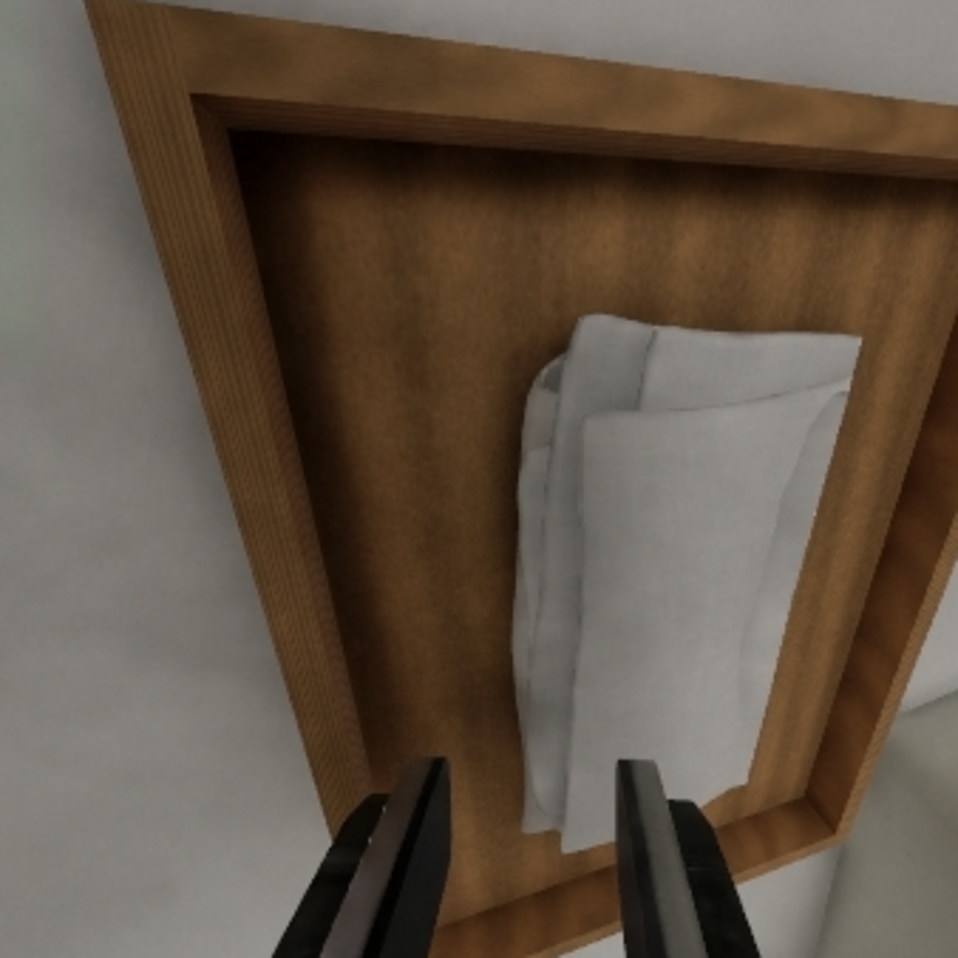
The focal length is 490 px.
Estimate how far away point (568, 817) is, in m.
0.143
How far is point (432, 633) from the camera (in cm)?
12.1
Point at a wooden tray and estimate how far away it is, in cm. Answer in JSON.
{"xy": [341, 100], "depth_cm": 6.4}
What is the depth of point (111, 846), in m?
0.126
